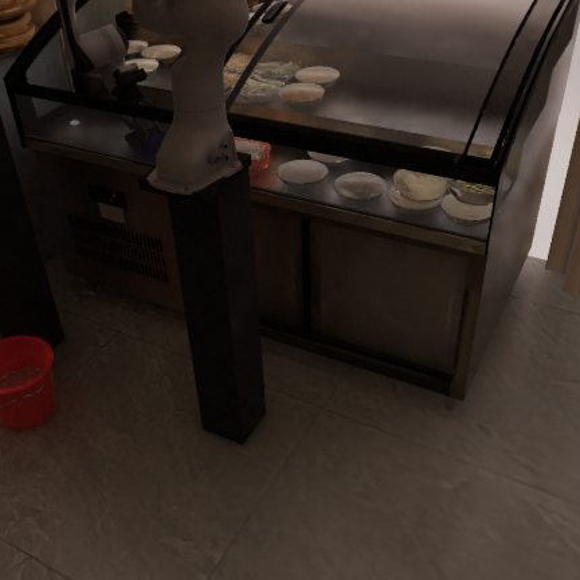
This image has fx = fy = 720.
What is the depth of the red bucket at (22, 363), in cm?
219.1
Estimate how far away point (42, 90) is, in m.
2.120
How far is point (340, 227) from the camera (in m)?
1.922
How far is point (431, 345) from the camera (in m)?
2.062
